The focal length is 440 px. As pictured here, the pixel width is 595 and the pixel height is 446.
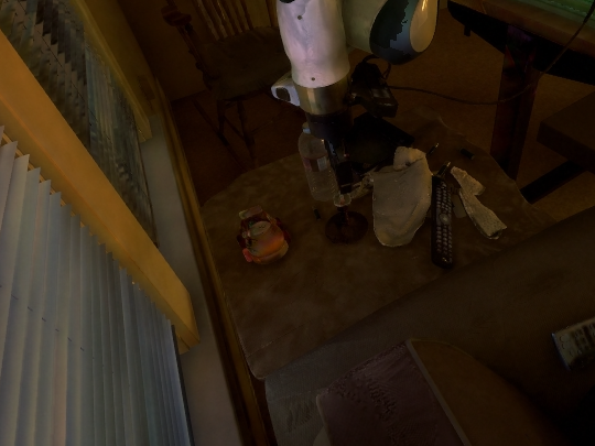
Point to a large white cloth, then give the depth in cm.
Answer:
[395, 200], 88.3 cm

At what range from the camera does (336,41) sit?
0.588 m

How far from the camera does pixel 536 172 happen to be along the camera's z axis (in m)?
1.658

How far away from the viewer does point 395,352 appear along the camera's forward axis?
1.325ft

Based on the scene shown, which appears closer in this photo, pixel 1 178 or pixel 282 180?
pixel 1 178

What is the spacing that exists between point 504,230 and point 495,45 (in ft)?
1.809

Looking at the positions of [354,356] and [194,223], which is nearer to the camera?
[354,356]

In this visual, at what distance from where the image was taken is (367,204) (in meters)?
0.948

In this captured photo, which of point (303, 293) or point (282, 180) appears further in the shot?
point (282, 180)

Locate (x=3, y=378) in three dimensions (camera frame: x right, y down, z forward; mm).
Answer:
(-208, 111, 332)

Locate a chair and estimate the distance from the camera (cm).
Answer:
(222, 119), 210.8 cm

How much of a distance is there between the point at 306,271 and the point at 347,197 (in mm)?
167

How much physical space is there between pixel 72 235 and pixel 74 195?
0.186ft

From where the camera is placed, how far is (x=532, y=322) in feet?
1.788

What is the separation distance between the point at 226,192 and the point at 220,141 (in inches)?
46.86

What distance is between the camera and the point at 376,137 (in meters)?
1.085

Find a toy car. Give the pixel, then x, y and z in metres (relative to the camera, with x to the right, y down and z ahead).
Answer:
(257, 240), at (-0.077, 0.035, 0.870)

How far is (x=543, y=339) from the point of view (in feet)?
1.756

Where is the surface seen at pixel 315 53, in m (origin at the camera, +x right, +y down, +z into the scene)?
(0.026, -0.228, 0.588)

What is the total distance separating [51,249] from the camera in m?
0.467

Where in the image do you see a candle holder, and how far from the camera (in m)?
(339, 230), 0.896 m
